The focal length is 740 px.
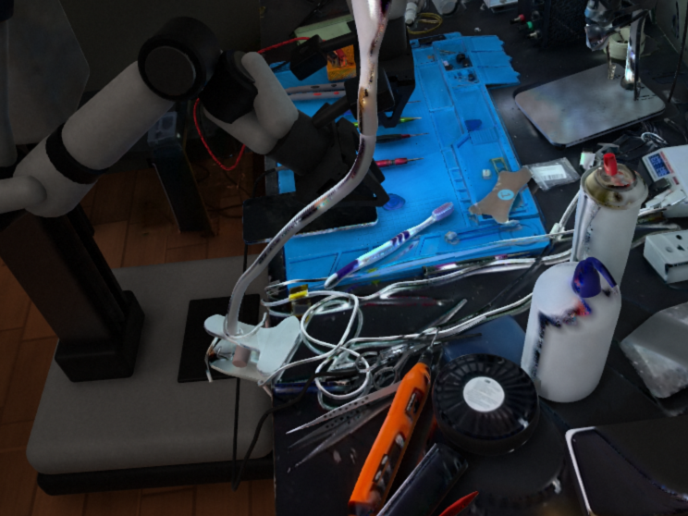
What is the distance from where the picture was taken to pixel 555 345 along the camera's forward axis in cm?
62.9

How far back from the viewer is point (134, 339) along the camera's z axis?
1.458 metres

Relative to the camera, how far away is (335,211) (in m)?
0.882

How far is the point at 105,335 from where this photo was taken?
1375mm

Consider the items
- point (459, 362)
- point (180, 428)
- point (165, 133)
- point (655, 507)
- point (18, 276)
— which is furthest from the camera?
point (165, 133)

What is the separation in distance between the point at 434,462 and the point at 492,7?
29.83 inches

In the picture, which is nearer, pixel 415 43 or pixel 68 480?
pixel 415 43

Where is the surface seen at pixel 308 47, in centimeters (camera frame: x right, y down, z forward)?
(-4.1, -24.4, 85.5)

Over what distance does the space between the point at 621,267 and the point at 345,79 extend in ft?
1.752

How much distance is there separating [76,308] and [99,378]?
0.614ft

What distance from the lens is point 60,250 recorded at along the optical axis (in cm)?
121.2

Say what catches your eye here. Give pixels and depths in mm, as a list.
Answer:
- white plastic bottle (571, 361): 636 mm
- white aerosol can (618, 204): 625 mm
- black small fan (494, 419): 647 mm
- microscope (613, 90): 954 mm
- white clamp lamp (374, 6): 624 mm

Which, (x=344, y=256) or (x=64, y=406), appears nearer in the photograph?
(x=344, y=256)

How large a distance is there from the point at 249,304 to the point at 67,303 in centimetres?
35.9

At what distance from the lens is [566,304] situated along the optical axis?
1.993 ft

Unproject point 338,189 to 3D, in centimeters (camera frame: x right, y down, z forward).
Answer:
(-0.4, -6.1, 65.2)

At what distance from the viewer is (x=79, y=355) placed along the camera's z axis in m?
1.382

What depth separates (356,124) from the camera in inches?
38.43
